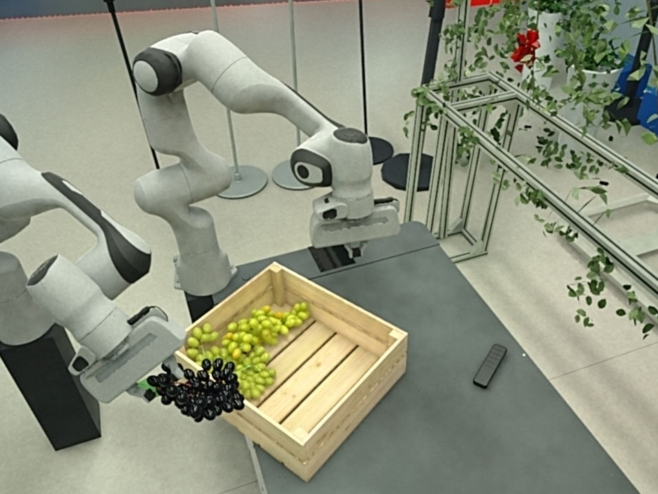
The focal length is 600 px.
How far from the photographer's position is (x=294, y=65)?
2.721 meters

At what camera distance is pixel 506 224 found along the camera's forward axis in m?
2.671

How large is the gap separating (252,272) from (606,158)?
1074mm

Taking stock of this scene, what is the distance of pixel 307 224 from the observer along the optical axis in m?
2.734

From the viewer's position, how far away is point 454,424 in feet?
4.411

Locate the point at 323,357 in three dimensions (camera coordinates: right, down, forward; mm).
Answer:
(-14, 277, 1500)

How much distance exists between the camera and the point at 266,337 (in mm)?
1491

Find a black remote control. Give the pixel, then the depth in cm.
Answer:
(482, 381), 141.4 cm

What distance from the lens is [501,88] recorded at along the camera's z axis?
2101mm

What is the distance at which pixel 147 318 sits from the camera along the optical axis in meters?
1.014

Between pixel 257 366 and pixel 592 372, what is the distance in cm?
122.1

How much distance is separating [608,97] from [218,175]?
1.027m

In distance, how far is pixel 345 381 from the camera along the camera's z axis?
4.721ft

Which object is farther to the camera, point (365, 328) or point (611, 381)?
point (611, 381)

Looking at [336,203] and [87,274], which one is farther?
[336,203]

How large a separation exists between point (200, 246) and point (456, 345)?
0.723 meters

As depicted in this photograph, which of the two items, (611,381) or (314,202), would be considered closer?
(314,202)

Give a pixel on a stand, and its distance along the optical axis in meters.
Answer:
(252, 186), 2.966 meters

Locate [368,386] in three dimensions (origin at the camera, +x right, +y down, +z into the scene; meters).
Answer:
(0.087, 0.306, 1.314)
